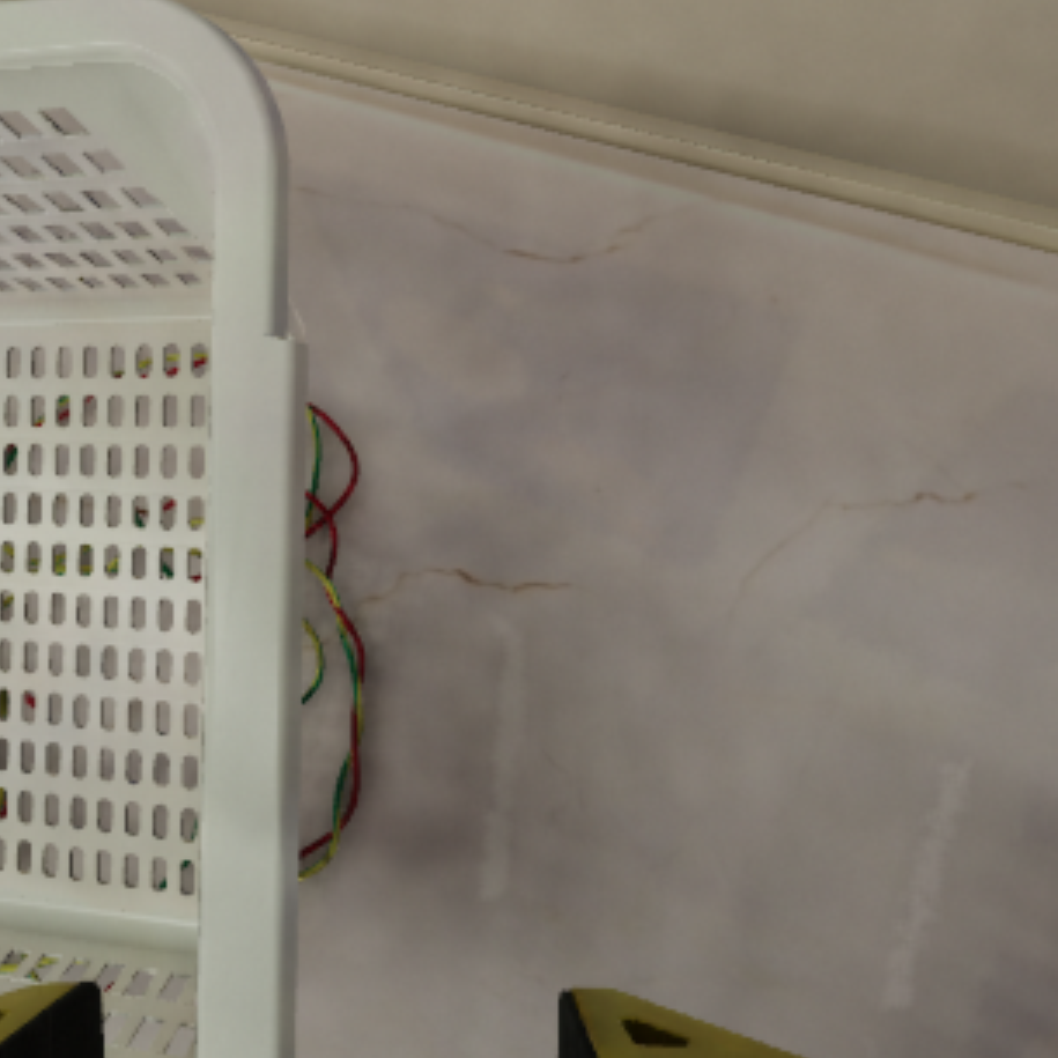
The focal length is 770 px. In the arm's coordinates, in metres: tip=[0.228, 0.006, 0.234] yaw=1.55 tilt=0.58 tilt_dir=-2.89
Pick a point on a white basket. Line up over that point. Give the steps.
White basket: pixel (213, 116)
Going straight down, the gripper lands at: (518, 875)
Error right in the picture ≈ -0.027 m
Error up in the picture ≈ 0.128 m
Picture right, in the arm's axes = (cos(yaw), sin(yaw)) = (cos(1.55), sin(1.55)) = (0.021, 1.000)
Picture up, in the arm's axes = (-sin(yaw), cos(yaw)) = (-1.000, 0.021)
Move = error right × picture right + error up × picture up = -0.027 × (0.021, 1.000) + 0.128 × (-1.000, 0.021) = (-0.129, -0.024) m
Target = tip + move = (0.228, 0.006) + (-0.129, -0.024) = (0.099, -0.018) m
Length of the move = √((-0.129)² + (-0.024)²) = 0.131 m
Lined up to begin with (within 0.02 m)? 0.131 ≥ 0.02, so no
